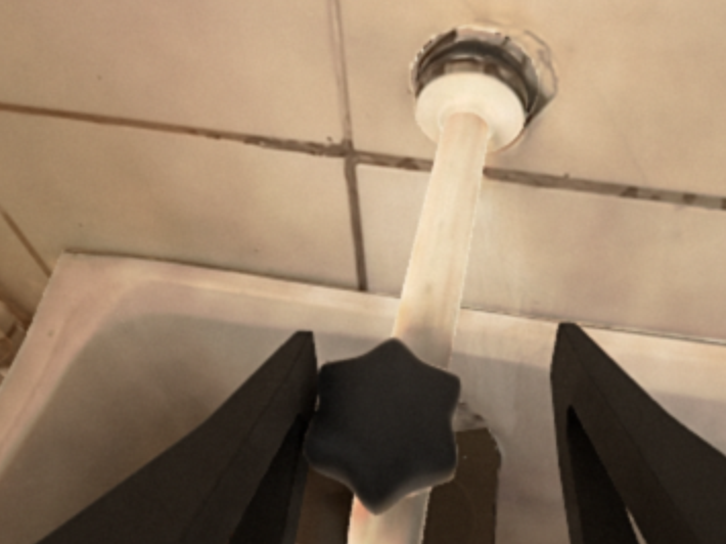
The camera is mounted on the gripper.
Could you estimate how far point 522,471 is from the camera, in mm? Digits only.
447
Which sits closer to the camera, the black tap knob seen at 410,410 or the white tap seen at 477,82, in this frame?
black tap knob
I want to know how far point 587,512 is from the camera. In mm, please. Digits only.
94
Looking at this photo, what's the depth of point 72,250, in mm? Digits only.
397
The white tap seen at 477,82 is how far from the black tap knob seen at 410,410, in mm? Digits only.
137
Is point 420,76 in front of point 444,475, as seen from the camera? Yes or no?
no
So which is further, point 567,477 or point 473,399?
point 473,399
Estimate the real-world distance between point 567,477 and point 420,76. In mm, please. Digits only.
161
